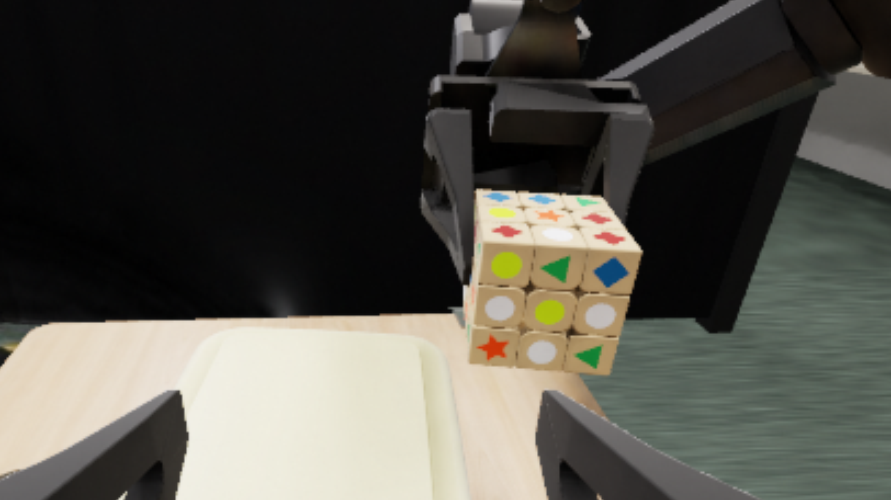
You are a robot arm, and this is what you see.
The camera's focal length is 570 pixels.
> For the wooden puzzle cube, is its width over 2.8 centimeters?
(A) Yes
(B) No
A
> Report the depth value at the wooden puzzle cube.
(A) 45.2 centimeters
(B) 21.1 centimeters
B
